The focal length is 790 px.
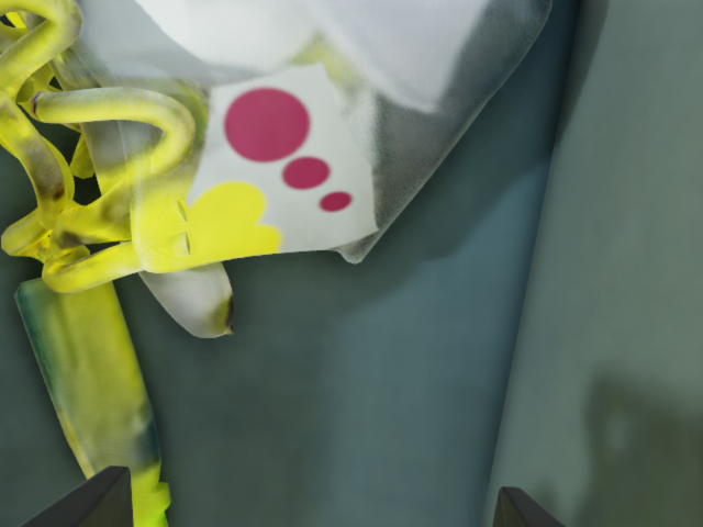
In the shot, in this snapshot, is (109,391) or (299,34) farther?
(109,391)

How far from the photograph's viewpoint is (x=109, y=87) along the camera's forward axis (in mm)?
178

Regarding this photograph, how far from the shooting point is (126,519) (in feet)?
0.35

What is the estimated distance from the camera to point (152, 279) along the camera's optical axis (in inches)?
7.93

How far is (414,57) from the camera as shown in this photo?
7.39 inches

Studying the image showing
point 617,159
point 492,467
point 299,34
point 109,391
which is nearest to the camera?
point 299,34

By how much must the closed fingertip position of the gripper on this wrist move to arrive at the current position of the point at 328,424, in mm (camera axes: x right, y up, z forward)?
(-2, -16, 141)

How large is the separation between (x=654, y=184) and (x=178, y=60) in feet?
0.36

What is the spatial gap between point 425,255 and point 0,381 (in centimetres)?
13.4

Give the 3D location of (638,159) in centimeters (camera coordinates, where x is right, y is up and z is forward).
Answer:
(6.8, 2.4, 18.5)

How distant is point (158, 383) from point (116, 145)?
0.09 m

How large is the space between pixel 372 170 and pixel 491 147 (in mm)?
56

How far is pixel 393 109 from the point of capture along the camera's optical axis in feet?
0.64

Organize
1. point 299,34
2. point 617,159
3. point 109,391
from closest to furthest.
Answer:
point 299,34
point 617,159
point 109,391

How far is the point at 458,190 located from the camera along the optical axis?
0.24 meters

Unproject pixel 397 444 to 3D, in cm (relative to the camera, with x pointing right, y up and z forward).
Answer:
(1.5, -5.9, 25.7)

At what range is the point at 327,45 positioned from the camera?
17.9 cm

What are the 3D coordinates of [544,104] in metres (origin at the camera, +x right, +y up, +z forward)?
(0.059, 0.049, 0.241)

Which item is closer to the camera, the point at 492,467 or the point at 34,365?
the point at 34,365

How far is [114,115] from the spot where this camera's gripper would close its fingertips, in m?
0.10

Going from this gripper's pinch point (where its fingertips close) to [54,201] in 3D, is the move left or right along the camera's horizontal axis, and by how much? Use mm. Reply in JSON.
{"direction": "left", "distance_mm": 67}

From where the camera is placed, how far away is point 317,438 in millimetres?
253

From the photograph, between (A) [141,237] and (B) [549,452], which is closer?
(A) [141,237]

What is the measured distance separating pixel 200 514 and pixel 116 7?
0.523ft

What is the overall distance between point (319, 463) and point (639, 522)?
0.381ft

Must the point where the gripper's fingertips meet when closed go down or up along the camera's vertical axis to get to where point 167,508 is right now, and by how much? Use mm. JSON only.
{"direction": "down", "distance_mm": 43}

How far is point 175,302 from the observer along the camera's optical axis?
8.09 inches
